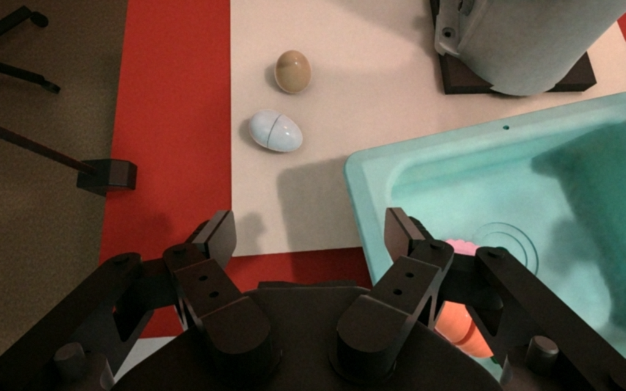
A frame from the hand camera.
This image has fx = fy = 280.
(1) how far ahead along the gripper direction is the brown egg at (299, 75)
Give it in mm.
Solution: 200 mm.
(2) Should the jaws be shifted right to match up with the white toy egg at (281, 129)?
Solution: No.
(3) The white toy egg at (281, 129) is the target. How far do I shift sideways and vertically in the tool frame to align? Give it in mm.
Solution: Left by 31 mm, then up by 31 mm.
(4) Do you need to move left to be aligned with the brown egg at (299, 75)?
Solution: Yes.
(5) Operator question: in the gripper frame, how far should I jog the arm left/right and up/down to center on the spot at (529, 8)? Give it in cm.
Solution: Right by 20.0 cm, then up by 13.9 cm.
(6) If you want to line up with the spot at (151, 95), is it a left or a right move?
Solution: Left.
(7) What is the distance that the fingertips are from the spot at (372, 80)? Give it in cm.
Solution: 26.0 cm.
